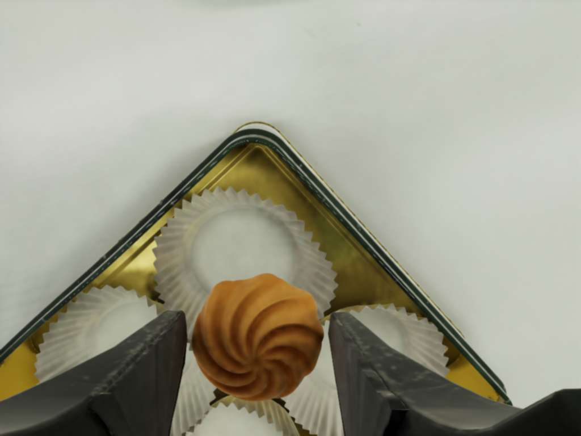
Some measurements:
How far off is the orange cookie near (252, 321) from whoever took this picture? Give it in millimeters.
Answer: 138 millimeters
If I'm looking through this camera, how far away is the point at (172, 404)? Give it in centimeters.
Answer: 13.4 centimeters
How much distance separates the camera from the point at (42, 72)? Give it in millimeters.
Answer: 207 millimeters
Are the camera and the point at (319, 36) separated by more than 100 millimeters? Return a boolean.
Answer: True
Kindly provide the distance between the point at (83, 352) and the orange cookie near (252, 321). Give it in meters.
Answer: 0.142 meters
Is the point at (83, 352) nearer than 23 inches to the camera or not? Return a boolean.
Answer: True
